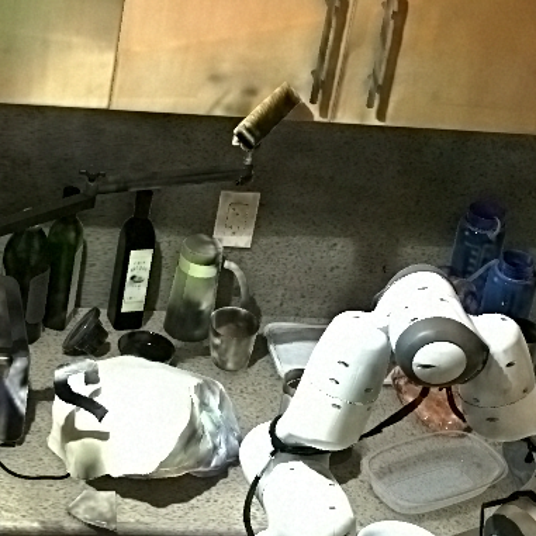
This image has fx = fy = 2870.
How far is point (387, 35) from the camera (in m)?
4.504
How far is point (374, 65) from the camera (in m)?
4.499
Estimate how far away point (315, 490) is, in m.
4.087
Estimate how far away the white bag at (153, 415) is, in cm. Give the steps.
True size ≈ 31.2 cm
Edge pixels: (52, 418), (238, 414)
Size in pixels = √((238 − 52)² + (418 − 414)²) = 186 px
Depth = focal length × true size / size in pixels = 2870 × 31.2 / 186 = 481.4 cm
